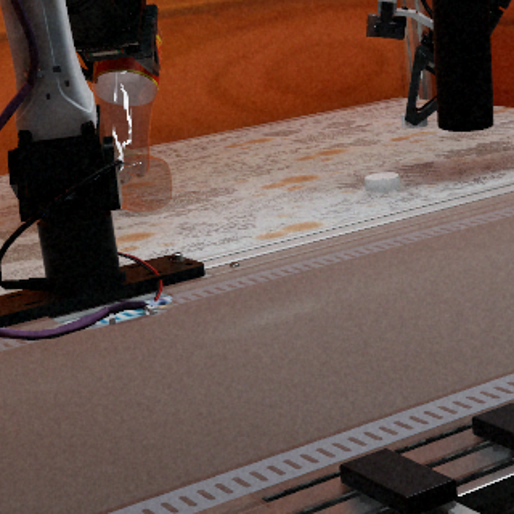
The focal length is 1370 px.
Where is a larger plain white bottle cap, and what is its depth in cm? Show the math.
Pixel: (389, 179)
Edge pixels: (364, 184), (399, 179)
Size in pixels = √((399 − 364)² + (184 − 179)²) = 35 px
True size ≈ 3.9 cm
Distance = focal length × true size / size in pixels = 1370 × 3.9 / 35 = 152.7 cm
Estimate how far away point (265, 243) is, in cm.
131.7
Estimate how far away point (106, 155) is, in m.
1.157
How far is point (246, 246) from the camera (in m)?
1.312
